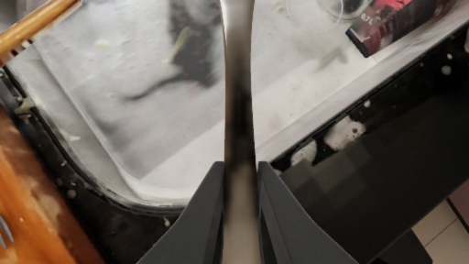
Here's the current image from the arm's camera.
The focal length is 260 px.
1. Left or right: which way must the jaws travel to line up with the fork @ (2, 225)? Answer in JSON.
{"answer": "left"}
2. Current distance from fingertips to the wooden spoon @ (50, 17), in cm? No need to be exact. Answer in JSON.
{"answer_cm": 17}
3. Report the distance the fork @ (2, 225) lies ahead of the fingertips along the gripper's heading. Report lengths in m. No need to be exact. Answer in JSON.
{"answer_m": 0.03}
